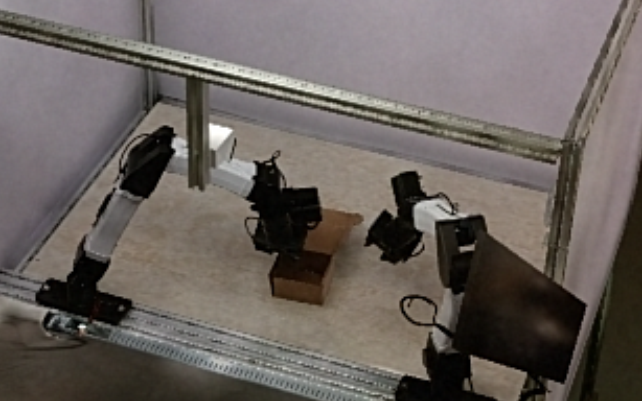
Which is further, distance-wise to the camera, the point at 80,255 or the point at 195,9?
the point at 195,9

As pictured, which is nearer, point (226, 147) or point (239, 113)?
point (226, 147)

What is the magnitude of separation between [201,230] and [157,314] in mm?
288

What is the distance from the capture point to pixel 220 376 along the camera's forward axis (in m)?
3.26

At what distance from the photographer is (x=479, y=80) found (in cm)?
370.7

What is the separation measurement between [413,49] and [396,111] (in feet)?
4.15

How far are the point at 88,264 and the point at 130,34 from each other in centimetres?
79.4

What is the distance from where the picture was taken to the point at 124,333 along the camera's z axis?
10.999 feet

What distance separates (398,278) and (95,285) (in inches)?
25.83

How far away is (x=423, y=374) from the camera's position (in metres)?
3.28

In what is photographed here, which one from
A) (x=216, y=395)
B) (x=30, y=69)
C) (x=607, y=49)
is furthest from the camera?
(x=30, y=69)

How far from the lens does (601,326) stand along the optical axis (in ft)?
13.02

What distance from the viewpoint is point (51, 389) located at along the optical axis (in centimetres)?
321.6

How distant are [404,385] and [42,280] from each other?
2.726 feet

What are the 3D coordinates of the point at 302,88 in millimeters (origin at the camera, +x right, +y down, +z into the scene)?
(-30, -176, 2520)

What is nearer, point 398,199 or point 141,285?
point 398,199

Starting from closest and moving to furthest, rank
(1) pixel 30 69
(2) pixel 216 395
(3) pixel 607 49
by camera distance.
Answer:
(3) pixel 607 49
(2) pixel 216 395
(1) pixel 30 69

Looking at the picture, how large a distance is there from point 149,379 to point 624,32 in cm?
120.7

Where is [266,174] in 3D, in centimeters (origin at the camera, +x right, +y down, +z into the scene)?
(-10.9, -5.2, 322.4)

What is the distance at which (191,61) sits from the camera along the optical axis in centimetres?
257.2

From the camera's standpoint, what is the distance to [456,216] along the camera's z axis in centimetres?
299.4

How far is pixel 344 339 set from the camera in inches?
132.27

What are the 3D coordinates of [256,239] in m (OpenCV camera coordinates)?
(-0.135, 0.081, 3.357)
